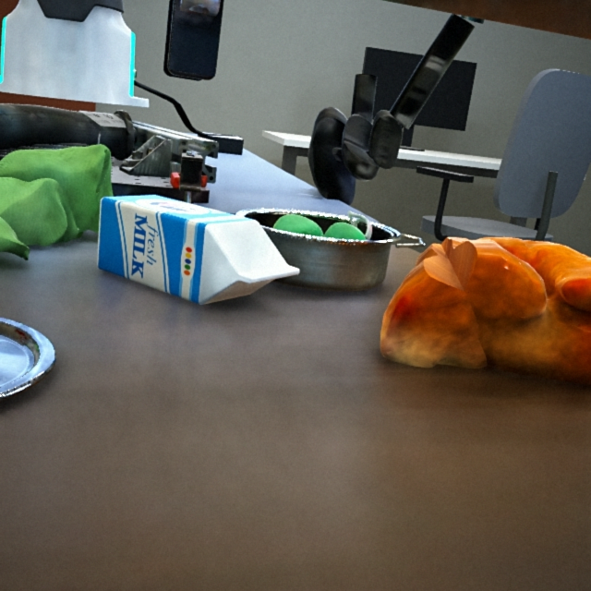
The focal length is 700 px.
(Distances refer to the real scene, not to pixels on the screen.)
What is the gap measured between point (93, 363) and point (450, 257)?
0.176 metres

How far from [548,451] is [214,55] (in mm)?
216

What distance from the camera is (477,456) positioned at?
0.702ft

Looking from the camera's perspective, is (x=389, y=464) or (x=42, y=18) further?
(x=42, y=18)

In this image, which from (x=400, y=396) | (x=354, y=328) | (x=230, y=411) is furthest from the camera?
(x=354, y=328)

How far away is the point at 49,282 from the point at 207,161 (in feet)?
2.386

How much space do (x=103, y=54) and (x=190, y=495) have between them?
0.734 m

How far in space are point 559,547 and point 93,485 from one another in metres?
0.115

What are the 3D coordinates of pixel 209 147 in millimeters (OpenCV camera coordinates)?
(-82, -141, 667)

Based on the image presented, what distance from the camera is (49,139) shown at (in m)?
0.682

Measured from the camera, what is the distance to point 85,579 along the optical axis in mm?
139

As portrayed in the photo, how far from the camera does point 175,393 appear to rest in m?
0.232

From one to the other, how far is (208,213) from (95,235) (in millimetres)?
140

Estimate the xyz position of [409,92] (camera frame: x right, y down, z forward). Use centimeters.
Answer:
(11.6, -20.6, 71.1)

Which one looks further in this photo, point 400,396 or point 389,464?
point 400,396

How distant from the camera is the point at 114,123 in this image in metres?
0.727

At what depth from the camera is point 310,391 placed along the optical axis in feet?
0.811

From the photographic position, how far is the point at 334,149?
772 mm

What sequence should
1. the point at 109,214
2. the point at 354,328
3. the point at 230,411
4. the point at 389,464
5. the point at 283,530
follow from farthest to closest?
the point at 109,214 > the point at 354,328 > the point at 230,411 > the point at 389,464 > the point at 283,530

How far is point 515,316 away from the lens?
0.277 m

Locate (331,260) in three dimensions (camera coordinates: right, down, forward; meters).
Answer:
(0.020, -0.019, 0.381)

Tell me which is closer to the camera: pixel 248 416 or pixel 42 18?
pixel 248 416

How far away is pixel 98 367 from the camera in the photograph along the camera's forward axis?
245 mm
